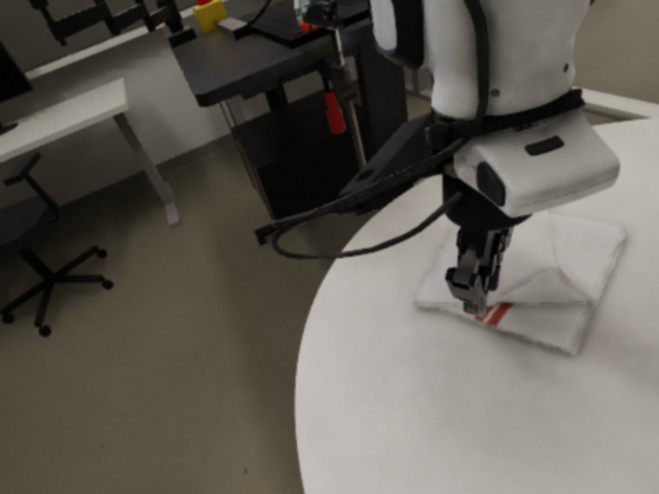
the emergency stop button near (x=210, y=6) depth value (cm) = 96
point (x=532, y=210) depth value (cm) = 25
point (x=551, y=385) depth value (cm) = 38
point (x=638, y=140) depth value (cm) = 67
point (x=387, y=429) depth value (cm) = 37
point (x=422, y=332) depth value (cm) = 46
